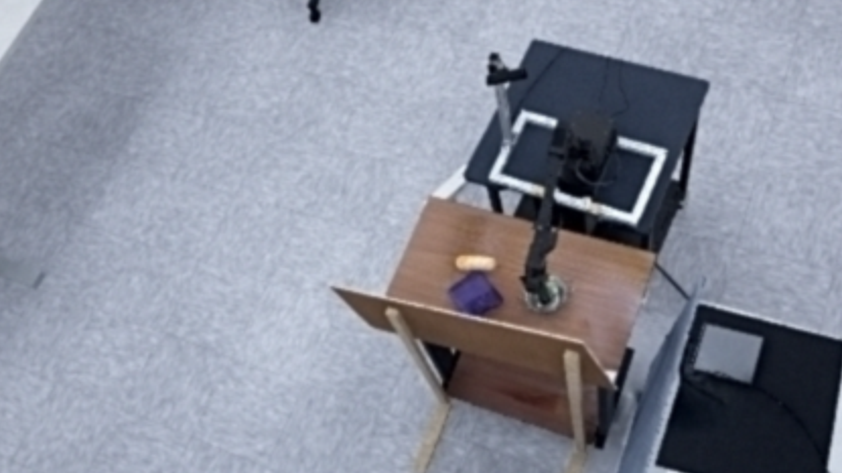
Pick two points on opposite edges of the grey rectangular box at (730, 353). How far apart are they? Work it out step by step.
Real span: about 13.6 cm
Edges: (696, 342), (758, 363)
Span in pixels = sqrt((758 - 696)^2 + (363 - 342)^2) = 65 px
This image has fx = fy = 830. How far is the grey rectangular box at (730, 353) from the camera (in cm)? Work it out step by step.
Distance = focal length * real span / span in pixels = 830 * 13.6 / 65 = 173.7 cm
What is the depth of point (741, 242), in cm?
270.9
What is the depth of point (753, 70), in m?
2.977
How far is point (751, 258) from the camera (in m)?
2.679
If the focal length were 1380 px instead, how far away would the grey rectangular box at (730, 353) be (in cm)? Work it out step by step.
Distance = focal length * real span / span in pixels = 1380 * 13.6 / 65 = 288.7 cm
